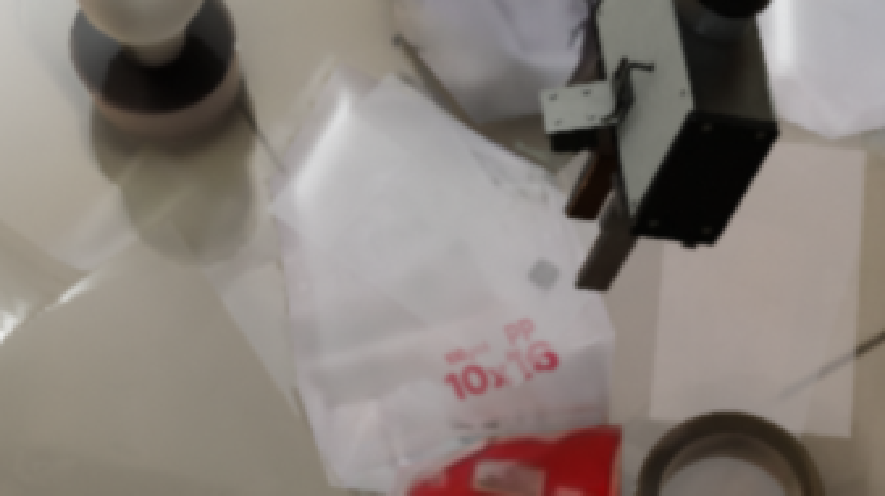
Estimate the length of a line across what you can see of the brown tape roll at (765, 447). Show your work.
Actual span ~ 8.1 cm
Edges: (649, 454), (808, 454)
Span in pixels = 808 - 649 = 159 px
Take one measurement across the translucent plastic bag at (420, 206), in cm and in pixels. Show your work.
Actual span ~ 16.4 cm
Edges: (327, 139), (574, 316)
Span in pixels = sqrt((574 - 327)**2 + (316 - 139)**2) = 304 px
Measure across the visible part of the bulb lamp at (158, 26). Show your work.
Actual span ~ 8.3 cm
Edges: (73, 26), (233, 26)
Span in pixels = 233 - 73 = 160 px
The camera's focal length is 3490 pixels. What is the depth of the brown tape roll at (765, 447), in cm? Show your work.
Depth = focal length * actual span / span in pixels = 3490 * 8.1 / 159 = 177.8 cm
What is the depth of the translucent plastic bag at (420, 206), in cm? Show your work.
Depth = focal length * actual span / span in pixels = 3490 * 16.4 / 304 = 188.3 cm
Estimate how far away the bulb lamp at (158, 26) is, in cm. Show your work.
Depth = focal length * actual span / span in pixels = 3490 * 8.3 / 160 = 181.0 cm
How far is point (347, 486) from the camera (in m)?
1.771
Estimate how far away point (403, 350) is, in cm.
180.5
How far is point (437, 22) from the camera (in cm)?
186.8
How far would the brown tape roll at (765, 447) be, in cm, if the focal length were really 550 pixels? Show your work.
Depth = focal length * actual span / span in pixels = 550 * 8.1 / 159 = 28.0 cm
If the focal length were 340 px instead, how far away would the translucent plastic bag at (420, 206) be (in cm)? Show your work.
Depth = focal length * actual span / span in pixels = 340 * 16.4 / 304 = 18.3 cm
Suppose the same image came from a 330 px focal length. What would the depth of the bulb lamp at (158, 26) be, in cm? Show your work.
Depth = focal length * actual span / span in pixels = 330 * 8.3 / 160 = 17.1 cm
